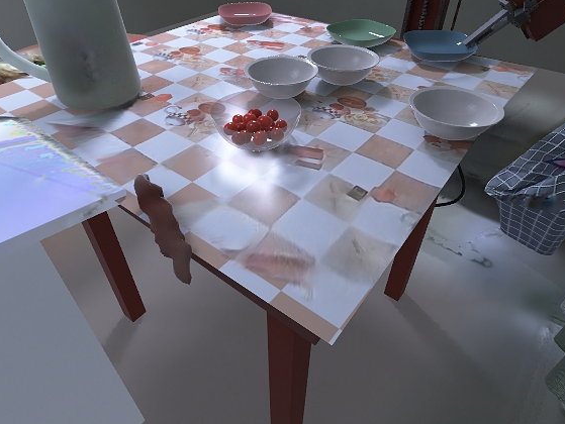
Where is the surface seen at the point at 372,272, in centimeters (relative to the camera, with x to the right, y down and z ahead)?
(9.4, 6.3, 40.6)

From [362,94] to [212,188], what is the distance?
37.2cm

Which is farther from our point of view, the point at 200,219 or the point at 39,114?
the point at 39,114

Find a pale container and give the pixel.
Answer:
(102,45)

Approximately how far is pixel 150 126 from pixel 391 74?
49.1cm

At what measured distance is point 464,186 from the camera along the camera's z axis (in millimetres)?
1676

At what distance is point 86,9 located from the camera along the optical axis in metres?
0.575

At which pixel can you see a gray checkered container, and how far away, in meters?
(550, 182), 1.199 meters

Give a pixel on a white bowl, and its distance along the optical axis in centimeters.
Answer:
[283, 70], 74.6 centimeters

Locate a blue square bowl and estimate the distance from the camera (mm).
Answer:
(454, 45), 890 mm

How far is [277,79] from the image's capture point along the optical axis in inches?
29.37

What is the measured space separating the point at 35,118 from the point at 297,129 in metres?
0.450

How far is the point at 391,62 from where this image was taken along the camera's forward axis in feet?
2.755

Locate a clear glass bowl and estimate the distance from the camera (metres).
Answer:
(285, 107), 0.605 metres

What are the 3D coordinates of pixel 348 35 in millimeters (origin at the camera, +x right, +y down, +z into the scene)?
(164, -441, 962)

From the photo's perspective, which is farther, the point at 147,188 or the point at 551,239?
the point at 551,239

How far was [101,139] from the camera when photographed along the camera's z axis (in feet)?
1.963

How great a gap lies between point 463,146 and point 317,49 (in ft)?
1.158

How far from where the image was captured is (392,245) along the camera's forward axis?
0.434 metres

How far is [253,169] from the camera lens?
54.2cm

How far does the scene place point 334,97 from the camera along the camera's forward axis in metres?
0.711

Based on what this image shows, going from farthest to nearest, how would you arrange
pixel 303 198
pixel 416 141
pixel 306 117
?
pixel 306 117
pixel 416 141
pixel 303 198
